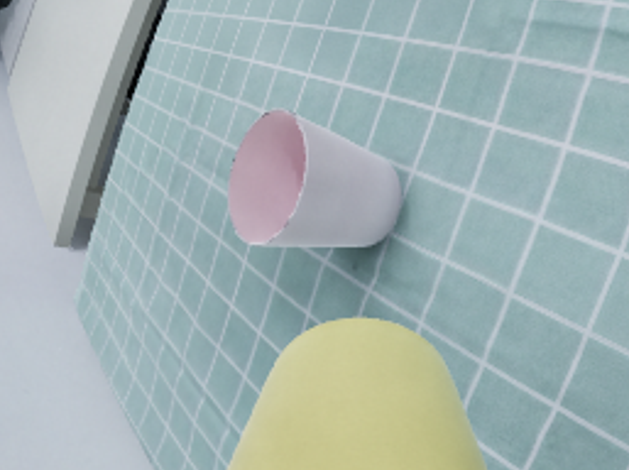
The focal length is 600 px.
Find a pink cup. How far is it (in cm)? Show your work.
Location: (290, 187)
Opposite edges: (230, 177), (398, 177)
Span in pixels = 398 − 230 = 168 px
Real span ≈ 10.0 cm
Distance = focal length × real span / span in pixels = 600 × 10.0 / 168 = 35.7 cm
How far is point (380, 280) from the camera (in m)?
0.36
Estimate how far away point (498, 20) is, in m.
0.34
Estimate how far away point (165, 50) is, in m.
0.70
